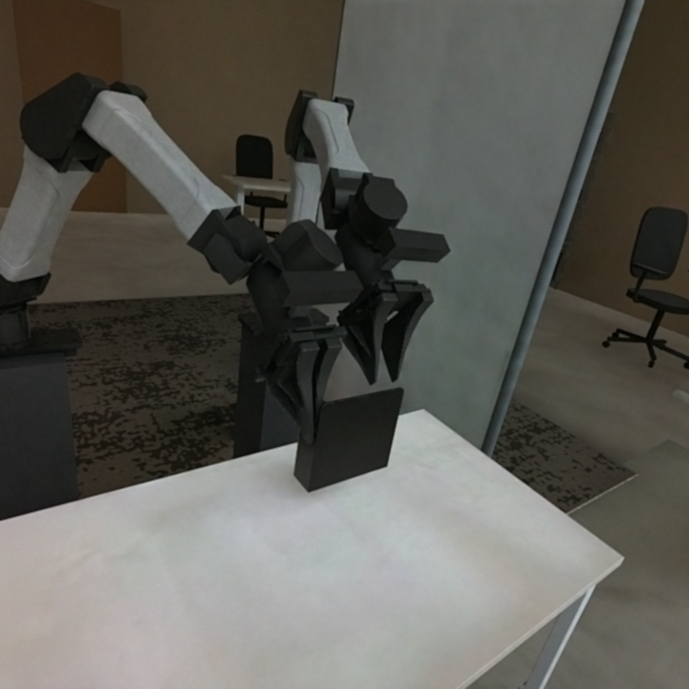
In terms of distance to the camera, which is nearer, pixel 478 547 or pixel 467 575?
pixel 467 575

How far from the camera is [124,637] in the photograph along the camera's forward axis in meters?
0.442

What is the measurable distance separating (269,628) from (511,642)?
25.5 centimetres

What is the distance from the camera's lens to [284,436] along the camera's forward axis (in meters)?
1.088

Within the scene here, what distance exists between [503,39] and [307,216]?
2.378ft

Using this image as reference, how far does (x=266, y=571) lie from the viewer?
20.90 inches

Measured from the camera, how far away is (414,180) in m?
1.447

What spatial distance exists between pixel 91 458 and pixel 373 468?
1.514 m

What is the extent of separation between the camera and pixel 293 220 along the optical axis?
88.9 cm

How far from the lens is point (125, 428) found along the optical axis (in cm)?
193.1

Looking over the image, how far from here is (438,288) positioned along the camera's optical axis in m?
1.408

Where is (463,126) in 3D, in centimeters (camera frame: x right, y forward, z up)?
(32.2, 126.9, 59.1)

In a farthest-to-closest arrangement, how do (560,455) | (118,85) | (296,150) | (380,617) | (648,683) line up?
(560,455)
(648,683)
(296,150)
(118,85)
(380,617)

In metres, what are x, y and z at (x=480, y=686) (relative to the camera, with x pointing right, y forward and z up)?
(0.347, 1.199, -0.875)

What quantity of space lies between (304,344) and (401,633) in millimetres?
316

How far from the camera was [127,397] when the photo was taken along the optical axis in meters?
2.135

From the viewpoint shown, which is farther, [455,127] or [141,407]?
[141,407]
